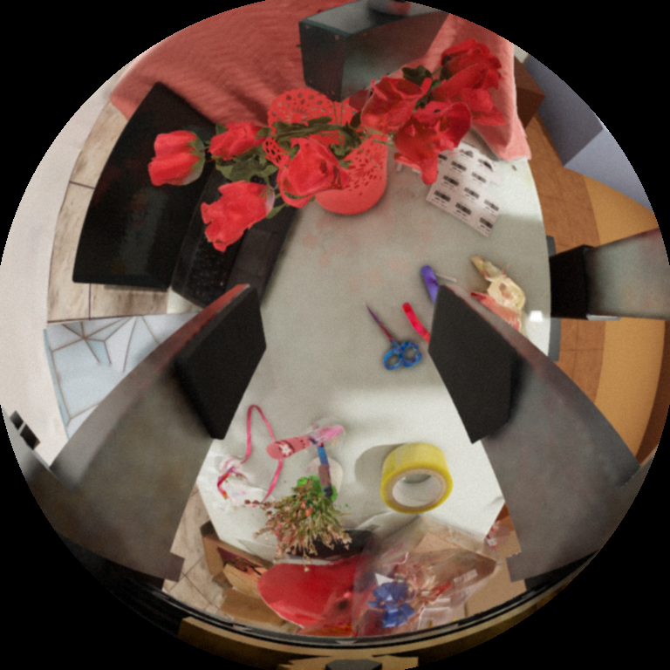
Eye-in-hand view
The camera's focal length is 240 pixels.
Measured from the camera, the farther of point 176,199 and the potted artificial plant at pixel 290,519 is point 176,199.
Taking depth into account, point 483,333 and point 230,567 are 99.3cm apart.
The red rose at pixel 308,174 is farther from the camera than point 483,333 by 6.7cm.
